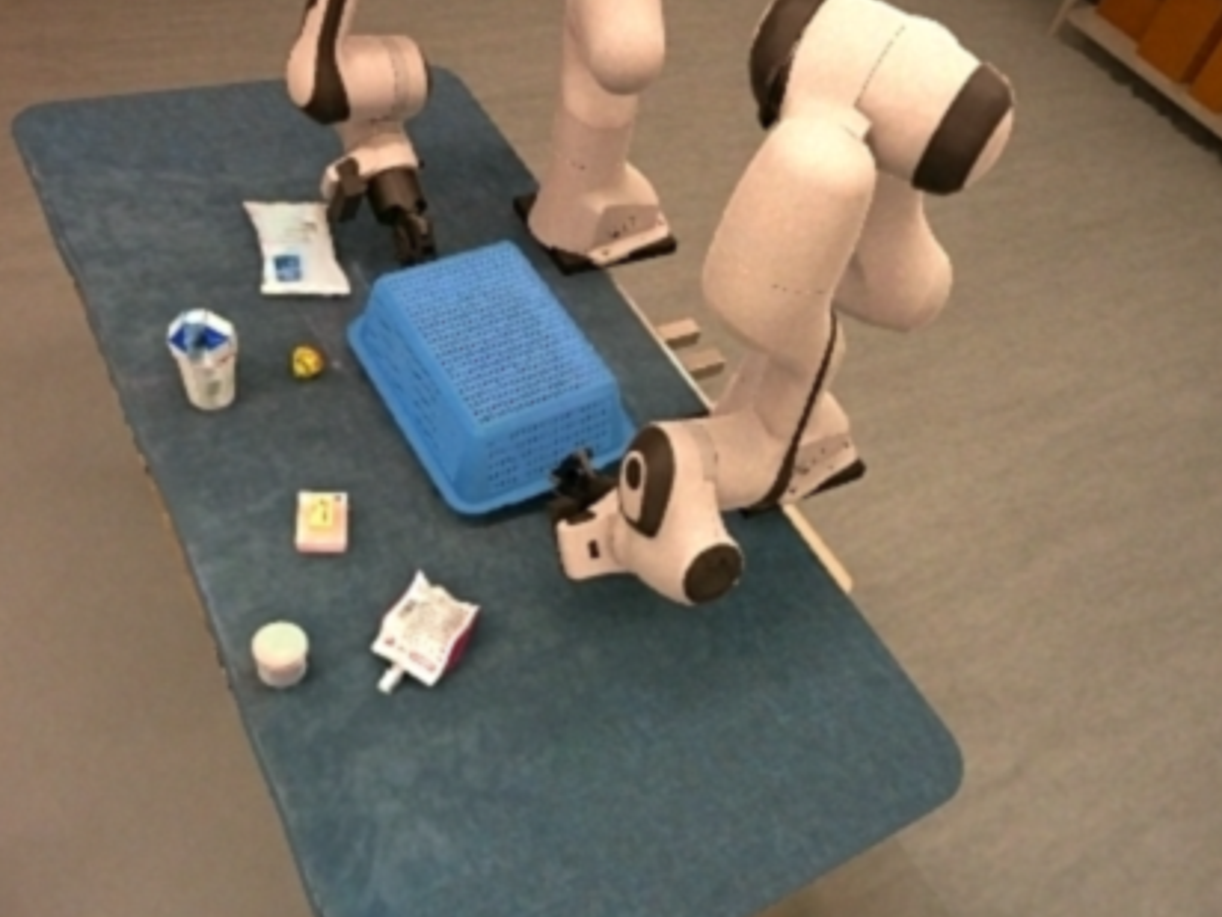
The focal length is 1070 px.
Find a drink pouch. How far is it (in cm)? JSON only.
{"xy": [425, 627], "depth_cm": 115.4}
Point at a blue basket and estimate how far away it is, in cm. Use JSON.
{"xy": [452, 473], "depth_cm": 128.1}
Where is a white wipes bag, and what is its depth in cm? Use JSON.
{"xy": [301, 232], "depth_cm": 151.3}
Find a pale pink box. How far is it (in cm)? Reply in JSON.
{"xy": [312, 544], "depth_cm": 121.0}
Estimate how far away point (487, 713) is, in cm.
114.7
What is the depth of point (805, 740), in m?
1.211
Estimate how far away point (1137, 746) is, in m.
2.249
